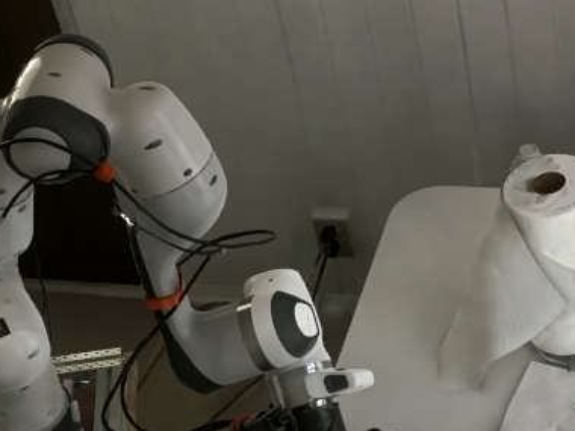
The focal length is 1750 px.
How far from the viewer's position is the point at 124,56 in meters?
3.46

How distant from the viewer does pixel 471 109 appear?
3304 mm

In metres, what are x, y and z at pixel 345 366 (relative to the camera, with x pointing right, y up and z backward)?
(0.085, -0.222, -2.564)

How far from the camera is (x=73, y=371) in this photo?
8.498 feet

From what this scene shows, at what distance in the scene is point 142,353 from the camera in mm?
3737

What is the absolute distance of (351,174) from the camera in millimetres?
3504

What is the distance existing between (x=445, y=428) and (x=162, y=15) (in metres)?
1.23

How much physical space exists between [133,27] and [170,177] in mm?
1449

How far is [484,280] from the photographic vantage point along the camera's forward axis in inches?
94.71

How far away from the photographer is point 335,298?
147.08 inches

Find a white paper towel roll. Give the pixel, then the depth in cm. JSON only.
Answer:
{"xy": [537, 269], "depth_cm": 236.8}

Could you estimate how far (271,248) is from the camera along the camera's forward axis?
12.198 ft

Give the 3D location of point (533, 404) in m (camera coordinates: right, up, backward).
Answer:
(0.341, -0.262, -2.434)

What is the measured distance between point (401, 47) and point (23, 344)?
53.09 inches
